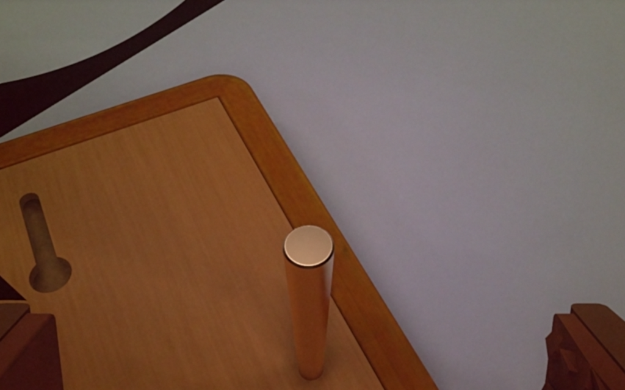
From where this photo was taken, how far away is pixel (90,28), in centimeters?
Around 22.2 cm.

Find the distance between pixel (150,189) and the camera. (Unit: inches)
Around 6.0 in.

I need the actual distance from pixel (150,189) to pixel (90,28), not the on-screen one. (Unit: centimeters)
Around 9.4 cm.

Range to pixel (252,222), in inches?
Around 5.8 in.

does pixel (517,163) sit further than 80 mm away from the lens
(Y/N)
Y.

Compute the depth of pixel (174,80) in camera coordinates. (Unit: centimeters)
Around 20.6 cm.

